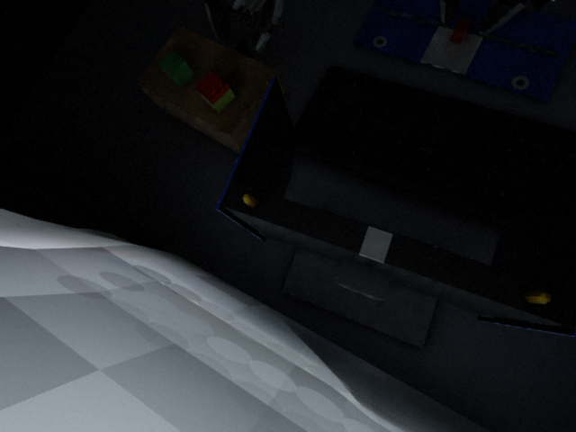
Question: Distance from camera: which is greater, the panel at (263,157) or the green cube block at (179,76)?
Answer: Depth comparison of the panel at (263,157) and the green cube block at (179,76): the farther is the green cube block.

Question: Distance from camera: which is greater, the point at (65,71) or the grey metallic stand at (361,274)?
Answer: Depth comparison of the point at (65,71) and the grey metallic stand at (361,274): the farther is the point at (65,71).

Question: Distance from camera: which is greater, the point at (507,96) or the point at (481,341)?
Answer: Depth comparison of the point at (507,96) and the point at (481,341): the farther is the point at (507,96).

